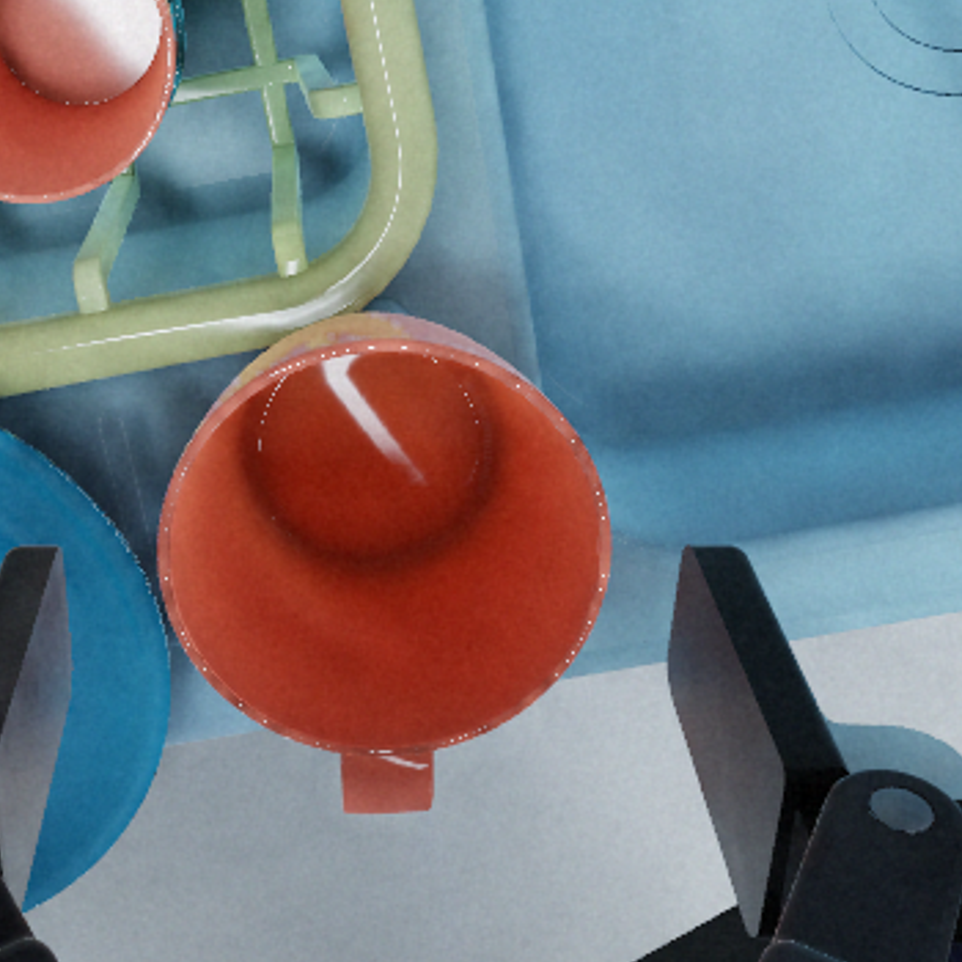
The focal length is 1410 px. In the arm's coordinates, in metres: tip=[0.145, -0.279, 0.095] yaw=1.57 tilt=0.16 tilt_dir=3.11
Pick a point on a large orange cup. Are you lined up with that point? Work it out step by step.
Large orange cup: at (405, 498)
Spot straight below the gripper: (356, 434)
Gap right in the picture ≈ 0.007 m
Gap up in the picture ≈ -0.011 m
Picture right, in the arm's axes = (cos(yaw), sin(yaw)) = (cos(1.57), sin(1.57)) = (0.001, 1.000)
Picture up, in the arm's axes = (-sin(yaw), cos(yaw)) = (-1.000, 0.001)
Move = gap right * picture right + gap up * picture up = 0.007 * (0.001, 1.000) + (-0.011) * (-1.000, 0.001) = (0.011, 0.007) m
New position = tip + move = (0.145, -0.279) + (0.011, 0.007) = (0.156, -0.272) m
Distance to move = sqrt(0.011^2 + 0.007^2) = 0.013 m
Lined up (within 0.02 m)? 0.013 < 0.02, so yes
